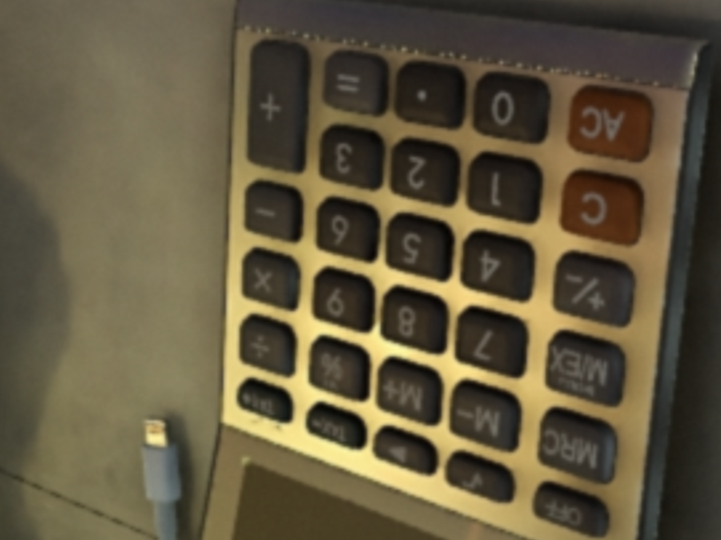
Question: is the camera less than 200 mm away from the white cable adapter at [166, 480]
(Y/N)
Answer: N

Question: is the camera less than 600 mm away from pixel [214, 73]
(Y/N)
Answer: Y

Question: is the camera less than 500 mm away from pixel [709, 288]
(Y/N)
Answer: Y

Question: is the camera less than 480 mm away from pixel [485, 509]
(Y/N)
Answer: Y

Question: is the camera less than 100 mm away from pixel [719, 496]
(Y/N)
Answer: N

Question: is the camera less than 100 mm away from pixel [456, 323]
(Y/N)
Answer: N

